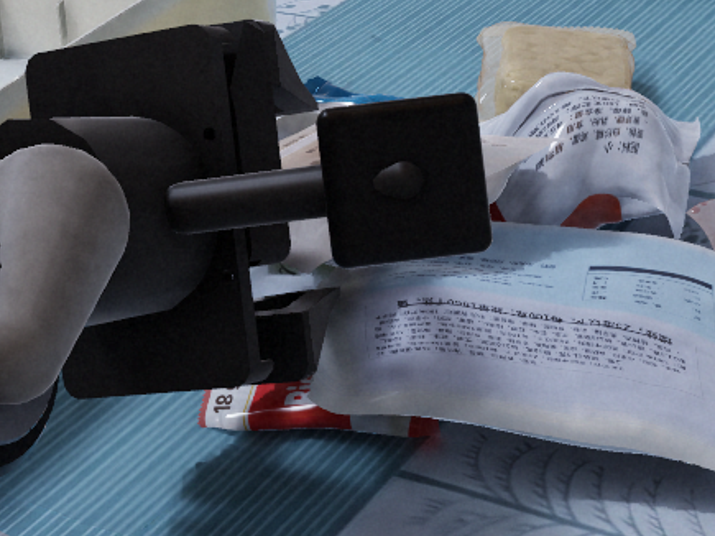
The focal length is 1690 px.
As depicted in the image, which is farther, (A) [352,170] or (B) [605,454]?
(B) [605,454]

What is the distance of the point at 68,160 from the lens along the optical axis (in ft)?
1.39

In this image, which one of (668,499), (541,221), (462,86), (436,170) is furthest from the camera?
(462,86)

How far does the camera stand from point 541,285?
1.872ft

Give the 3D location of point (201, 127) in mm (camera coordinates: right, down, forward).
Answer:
(-43, -39, 474)

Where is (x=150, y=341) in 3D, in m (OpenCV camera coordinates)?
(-0.059, 0.021, 0.488)

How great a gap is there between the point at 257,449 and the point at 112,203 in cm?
14.4

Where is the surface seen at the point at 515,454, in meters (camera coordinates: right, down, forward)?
(0.050, 0.059, 0.533)

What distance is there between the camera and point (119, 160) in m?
0.44

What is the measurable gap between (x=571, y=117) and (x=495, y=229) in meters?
0.06

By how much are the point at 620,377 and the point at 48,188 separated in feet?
0.65

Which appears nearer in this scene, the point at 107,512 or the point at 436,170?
the point at 436,170

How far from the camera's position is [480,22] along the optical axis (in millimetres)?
852

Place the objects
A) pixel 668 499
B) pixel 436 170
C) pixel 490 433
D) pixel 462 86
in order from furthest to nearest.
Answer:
pixel 462 86
pixel 490 433
pixel 668 499
pixel 436 170

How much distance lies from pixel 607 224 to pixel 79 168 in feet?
0.95

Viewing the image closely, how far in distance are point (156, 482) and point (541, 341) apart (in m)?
0.13

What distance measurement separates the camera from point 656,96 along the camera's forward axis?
76.1cm

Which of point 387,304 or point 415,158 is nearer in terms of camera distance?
point 415,158

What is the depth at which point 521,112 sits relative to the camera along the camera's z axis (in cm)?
64.7

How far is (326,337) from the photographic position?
54.8cm

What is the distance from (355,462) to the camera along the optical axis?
1.757 feet

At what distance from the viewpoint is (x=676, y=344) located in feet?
1.78

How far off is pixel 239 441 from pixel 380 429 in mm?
47
